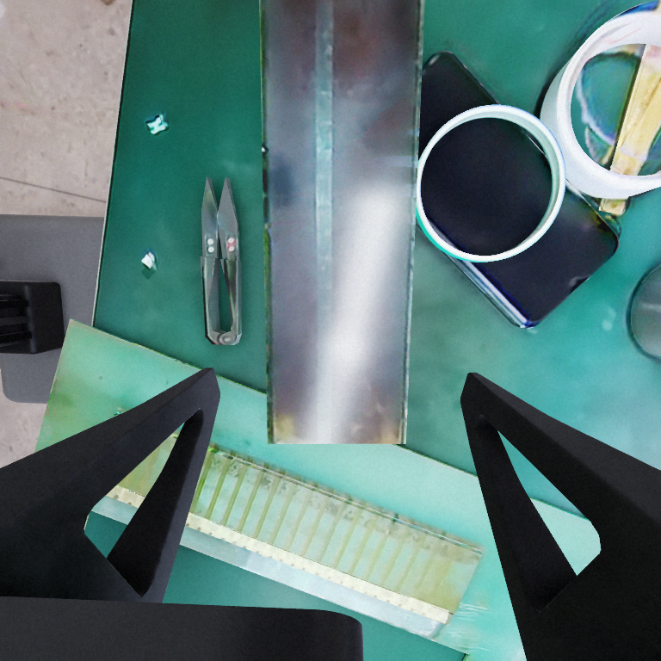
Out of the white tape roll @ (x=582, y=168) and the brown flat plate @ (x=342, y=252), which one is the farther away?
Looks like the white tape roll.
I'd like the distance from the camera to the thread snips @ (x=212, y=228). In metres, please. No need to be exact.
Estimated at 0.20 m.
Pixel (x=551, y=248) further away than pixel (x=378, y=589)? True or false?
false
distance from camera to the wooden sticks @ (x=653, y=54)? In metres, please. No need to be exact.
It's 0.18 m away.
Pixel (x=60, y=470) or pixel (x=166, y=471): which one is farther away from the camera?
I'd go with pixel (x=166, y=471).
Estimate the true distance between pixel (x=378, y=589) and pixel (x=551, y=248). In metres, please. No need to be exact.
0.25 m
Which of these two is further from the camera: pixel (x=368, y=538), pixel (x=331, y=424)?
My answer is pixel (x=368, y=538).
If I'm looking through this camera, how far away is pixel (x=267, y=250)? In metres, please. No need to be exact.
Roughly 0.15 m.
